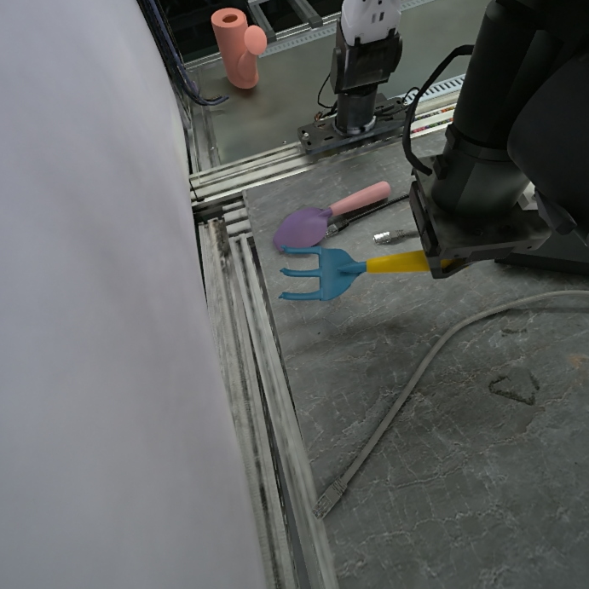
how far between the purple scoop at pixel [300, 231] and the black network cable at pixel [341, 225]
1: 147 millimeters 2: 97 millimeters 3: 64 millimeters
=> 3
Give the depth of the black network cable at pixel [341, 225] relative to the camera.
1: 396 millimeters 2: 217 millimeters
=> 1
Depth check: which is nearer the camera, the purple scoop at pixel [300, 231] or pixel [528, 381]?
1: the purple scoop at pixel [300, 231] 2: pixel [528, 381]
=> 2
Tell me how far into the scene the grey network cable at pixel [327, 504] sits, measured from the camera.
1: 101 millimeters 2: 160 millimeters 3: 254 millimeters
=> 3
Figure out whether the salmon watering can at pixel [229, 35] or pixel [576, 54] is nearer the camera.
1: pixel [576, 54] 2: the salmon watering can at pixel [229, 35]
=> 1
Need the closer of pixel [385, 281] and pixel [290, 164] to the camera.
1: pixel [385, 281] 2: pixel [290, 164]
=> 1
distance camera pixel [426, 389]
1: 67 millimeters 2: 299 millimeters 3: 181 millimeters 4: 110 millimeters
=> 2
